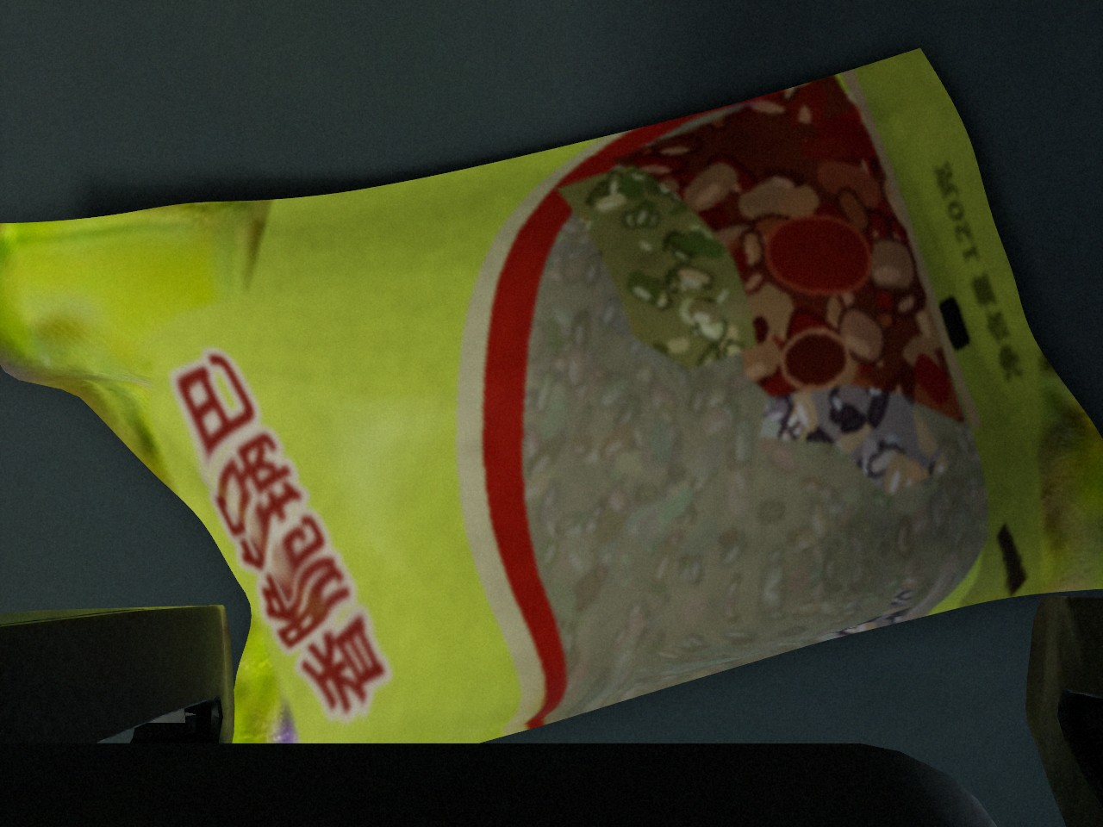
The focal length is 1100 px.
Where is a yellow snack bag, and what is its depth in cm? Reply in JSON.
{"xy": [507, 457], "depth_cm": 20.1}
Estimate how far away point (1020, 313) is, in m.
0.216
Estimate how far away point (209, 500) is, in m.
0.229
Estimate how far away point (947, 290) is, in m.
0.216
